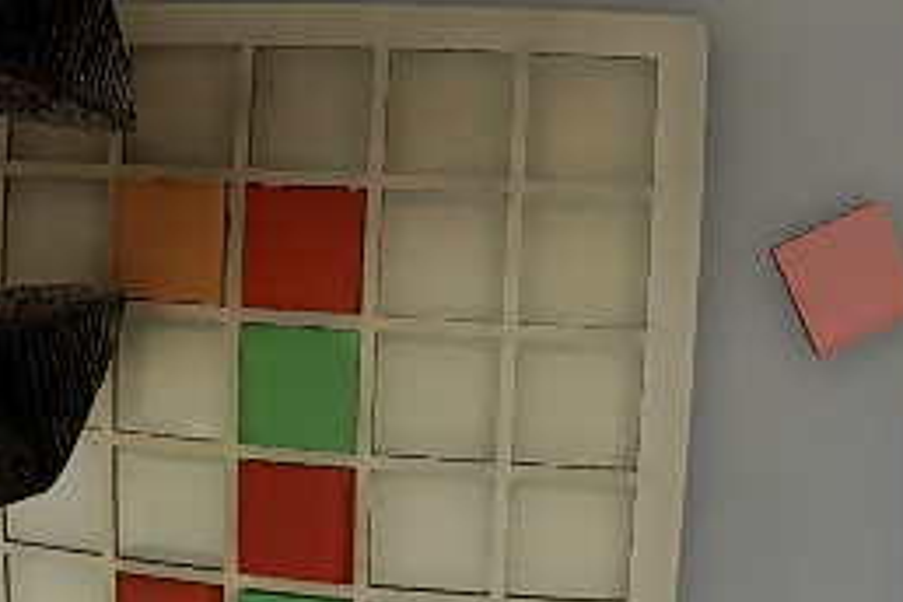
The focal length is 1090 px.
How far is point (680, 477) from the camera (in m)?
0.220
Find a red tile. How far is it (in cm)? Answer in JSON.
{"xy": [285, 516], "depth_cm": 22.3}
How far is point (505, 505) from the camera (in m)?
0.222
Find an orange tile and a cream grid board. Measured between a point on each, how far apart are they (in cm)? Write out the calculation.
Orange tile: at (187, 250), depth ≈ 22.4 cm
Cream grid board: at (505, 453), depth ≈ 22.2 cm
Difference in the image plane ≈ 7.9 cm
Depth difference = 22.4 - 22.2 = 0.2 cm
Straight-line distance = sqrt(difference in the image plane^2 + depth difference^2) = sqrt(7.9^2 + 0.2^2) = 7.9 cm
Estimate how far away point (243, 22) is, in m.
0.224
